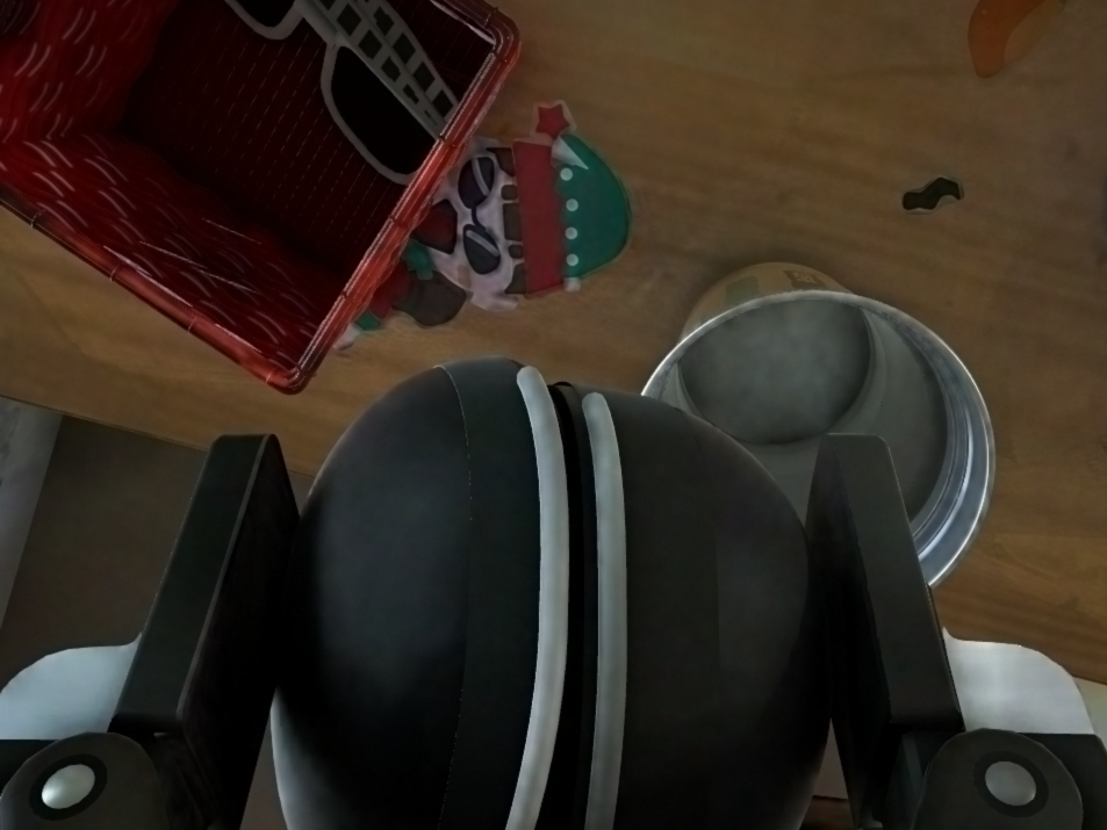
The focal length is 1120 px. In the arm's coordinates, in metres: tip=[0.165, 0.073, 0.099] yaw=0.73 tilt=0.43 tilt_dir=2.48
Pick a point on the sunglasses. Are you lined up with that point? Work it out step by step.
Sunglasses: pixel (373, 89)
Where the gripper would land: (570, 422)
Offset right in the image ~ -0.088 m
Offset up in the image ~ 0.038 m
Image right, in the arm's axes = (cos(yaw), sin(yaw)) = (cos(0.73), sin(0.73)) = (0.745, 0.667)
Image up, in the arm's axes = (-sin(yaw), cos(yaw)) = (-0.667, 0.745)
Move = offset right * image right + offset up * image up = -0.088 * (0.745, 0.667) + 0.038 * (-0.667, 0.745) = (-0.091, -0.030) m
Goal = tip + move = (0.165, 0.073) + (-0.091, -0.030) = (0.074, 0.043) m
Length of the move = sqrt((-0.091)**2 + (-0.030)**2) = 0.096 m
Lined up (within 0.02 m)? 0.096 >= 0.02, so no
